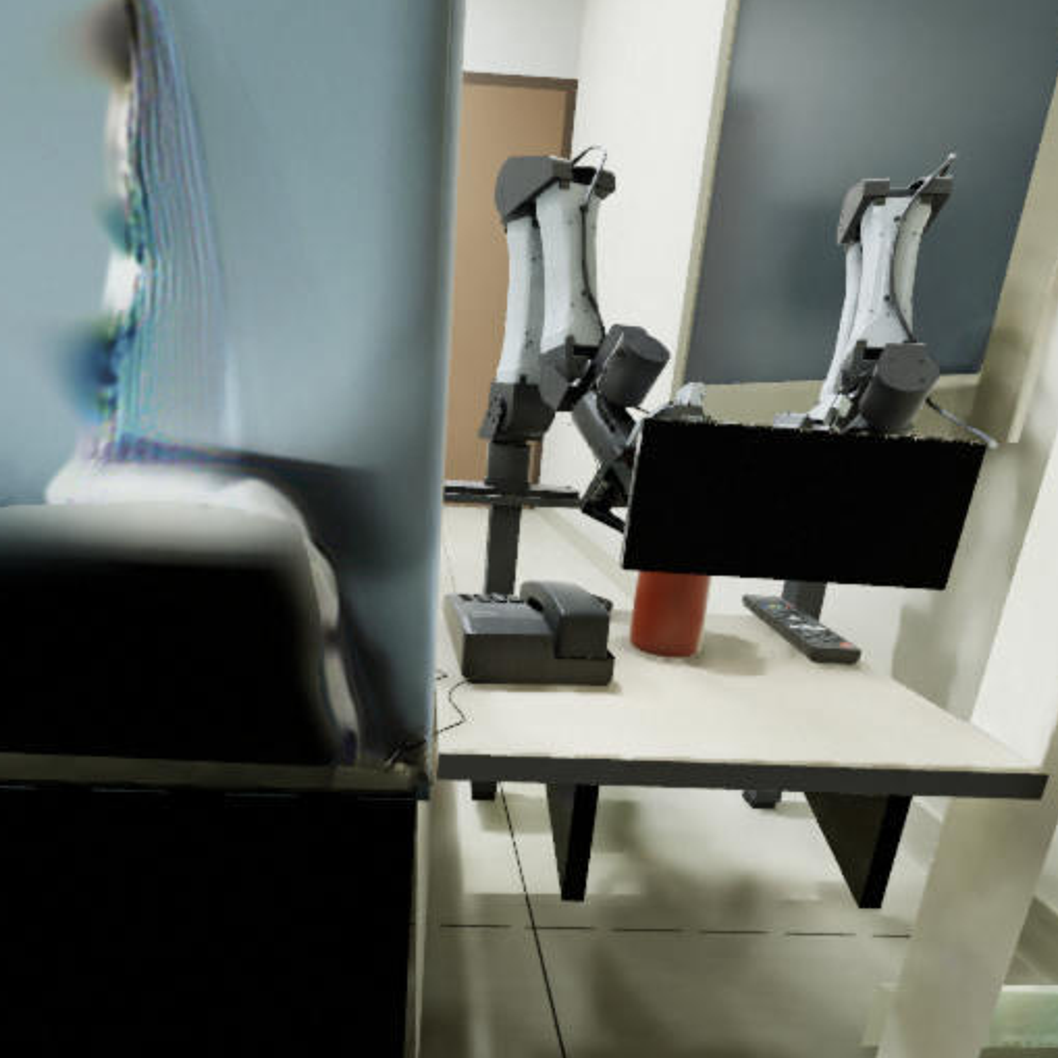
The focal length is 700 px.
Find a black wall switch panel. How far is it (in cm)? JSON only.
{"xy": [909, 489], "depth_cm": 46.1}
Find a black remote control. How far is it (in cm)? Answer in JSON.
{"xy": [813, 639], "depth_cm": 73.9}
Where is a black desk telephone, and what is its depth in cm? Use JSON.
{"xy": [497, 626], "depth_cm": 62.6}
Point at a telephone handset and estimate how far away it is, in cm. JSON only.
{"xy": [566, 610], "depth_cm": 62.3}
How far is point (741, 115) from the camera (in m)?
1.702
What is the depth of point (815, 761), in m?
0.520
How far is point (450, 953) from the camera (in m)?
0.817
